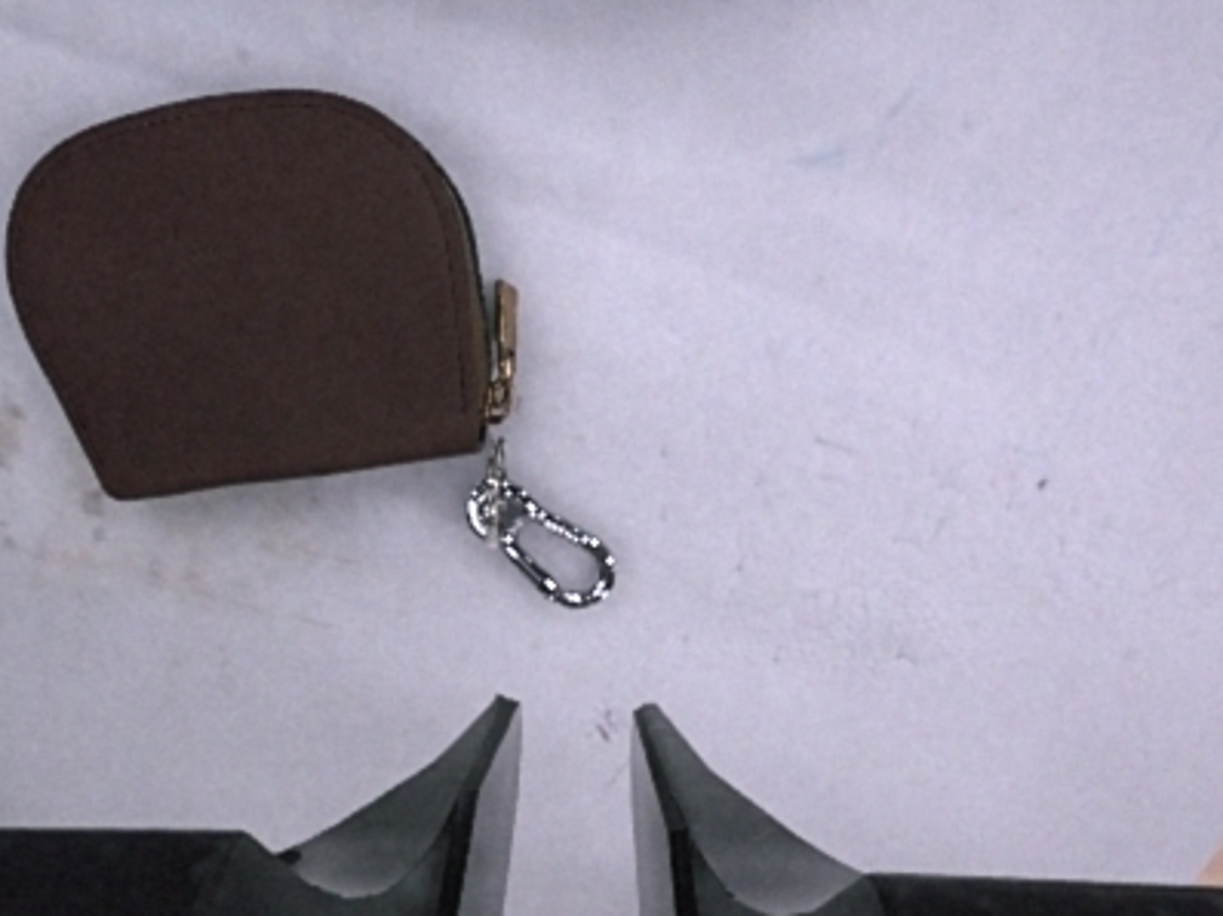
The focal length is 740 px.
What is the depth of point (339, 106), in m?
0.160
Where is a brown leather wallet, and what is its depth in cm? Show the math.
Pixel: (188, 241)
Endpoints: (19, 318), (479, 258)
Size in the image = √((479 - 19)² + (318 - 258)²) = 464 px
True size ≈ 11.0 cm
Distance = focal length · true size / size in the image = 740 · 11.0 / 464 = 17.5 cm
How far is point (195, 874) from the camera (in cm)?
3.3
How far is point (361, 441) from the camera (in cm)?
18.1
